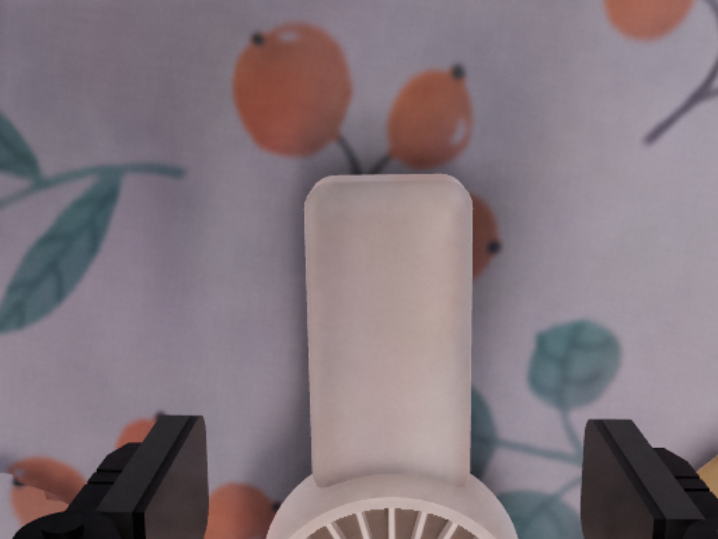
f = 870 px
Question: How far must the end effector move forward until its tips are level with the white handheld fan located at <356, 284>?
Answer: 1.4 in

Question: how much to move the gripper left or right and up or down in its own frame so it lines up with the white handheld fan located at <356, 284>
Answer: left by 0.3 in, then up by 1.0 in

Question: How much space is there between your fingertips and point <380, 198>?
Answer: 2.2 in

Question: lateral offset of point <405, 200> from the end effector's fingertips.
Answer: right by 0.1 in

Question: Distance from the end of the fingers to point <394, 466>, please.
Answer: 1.5 in

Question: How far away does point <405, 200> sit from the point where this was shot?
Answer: 7.0 in

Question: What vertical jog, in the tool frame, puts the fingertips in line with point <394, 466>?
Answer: down by 0.6 in

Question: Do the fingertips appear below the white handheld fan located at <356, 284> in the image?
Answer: yes

